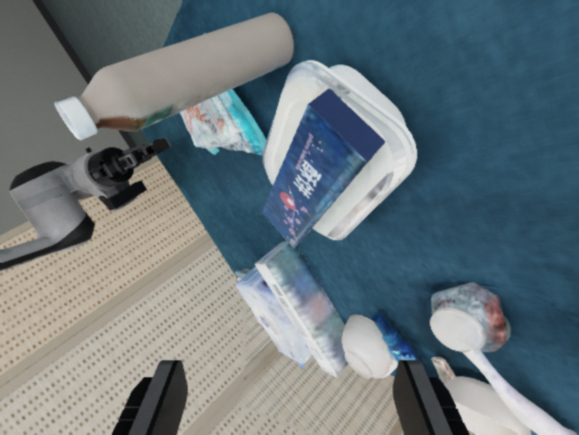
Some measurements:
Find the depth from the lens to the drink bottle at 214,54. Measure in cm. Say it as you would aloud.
Twenty-eight centimetres
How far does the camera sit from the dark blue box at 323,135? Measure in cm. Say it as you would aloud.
Twenty-three centimetres
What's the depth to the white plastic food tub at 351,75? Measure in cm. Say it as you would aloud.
Twenty-nine centimetres
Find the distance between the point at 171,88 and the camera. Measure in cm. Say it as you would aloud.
Twenty-seven centimetres
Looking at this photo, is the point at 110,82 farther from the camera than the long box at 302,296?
No
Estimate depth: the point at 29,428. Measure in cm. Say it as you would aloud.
Ninety-three centimetres
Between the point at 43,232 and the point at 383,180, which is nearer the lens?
The point at 383,180
